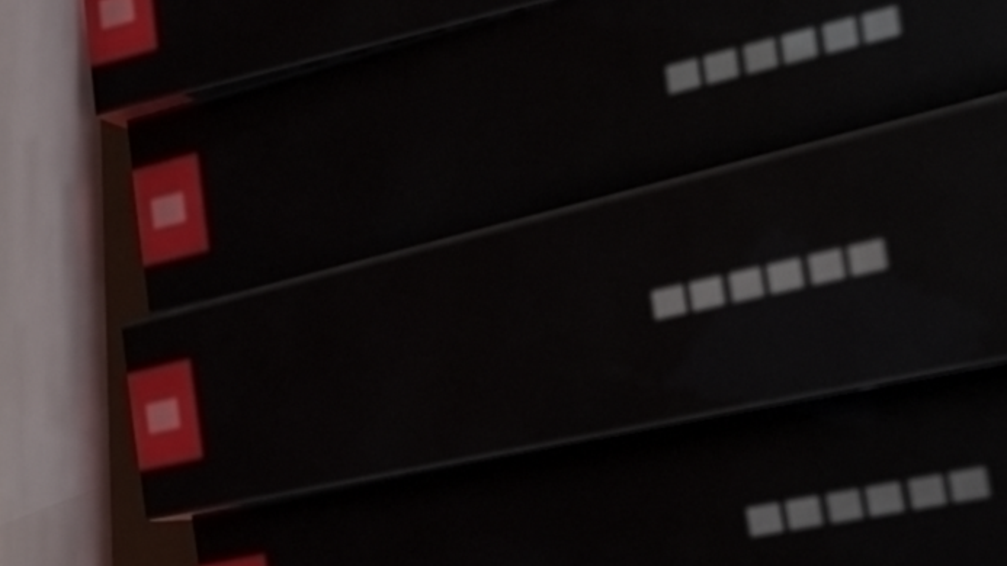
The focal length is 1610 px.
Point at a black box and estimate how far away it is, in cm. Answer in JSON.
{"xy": [480, 360], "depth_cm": 19.6}
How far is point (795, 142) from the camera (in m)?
0.183
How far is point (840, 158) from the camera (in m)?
0.176
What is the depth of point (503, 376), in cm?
19.5
